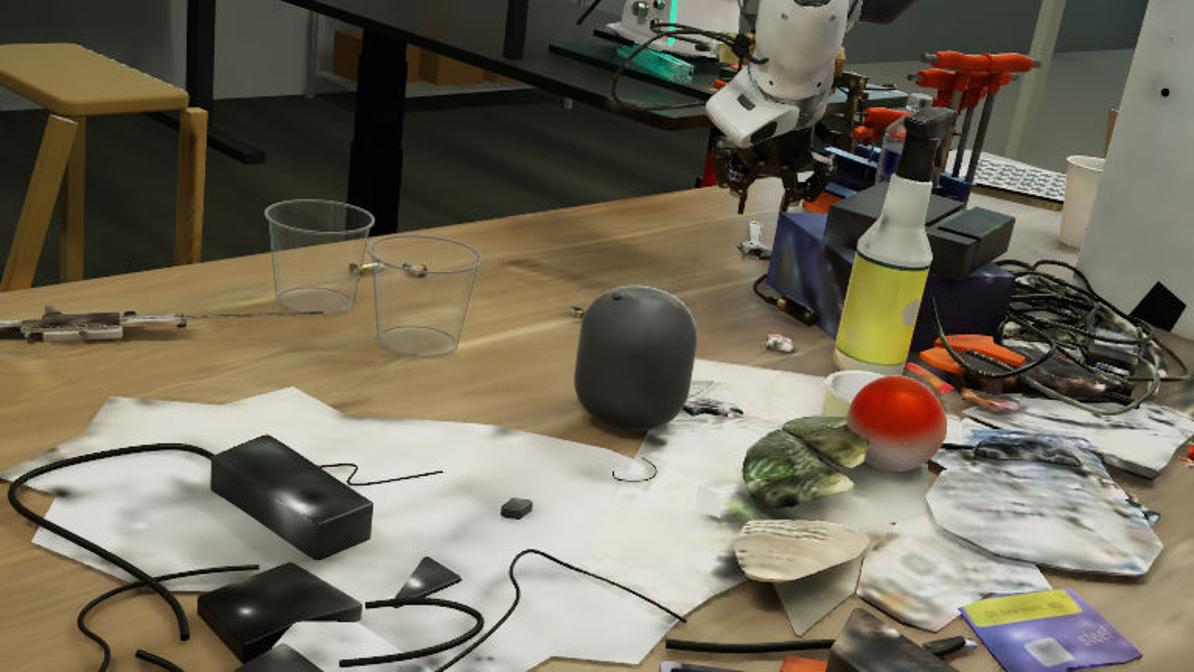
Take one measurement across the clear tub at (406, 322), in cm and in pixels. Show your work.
True span: about 8.0 cm
Opposite edges: (375, 296), (469, 296)
Span in the image = 469 - 375 = 94 px
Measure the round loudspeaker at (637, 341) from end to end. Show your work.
True span: about 11.6 cm
Opposite edges: (625, 430), (645, 286)
Span in the image = sqrt((645 - 625)^2 + (430 - 286)^2) = 145 px
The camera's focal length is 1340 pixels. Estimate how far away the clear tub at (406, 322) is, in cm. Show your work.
Depth = focal length * true span / span in the image = 1340 * 8.0 / 94 = 114.0 cm
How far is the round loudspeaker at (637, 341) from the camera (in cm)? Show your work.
Depth = focal length * true span / span in the image = 1340 * 11.6 / 145 = 107.2 cm
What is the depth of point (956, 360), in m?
1.213
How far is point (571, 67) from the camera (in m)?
2.028
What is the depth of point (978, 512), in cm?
99.7
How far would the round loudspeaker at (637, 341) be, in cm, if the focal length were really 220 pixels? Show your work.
Depth = focal length * true span / span in the image = 220 * 11.6 / 145 = 17.6 cm
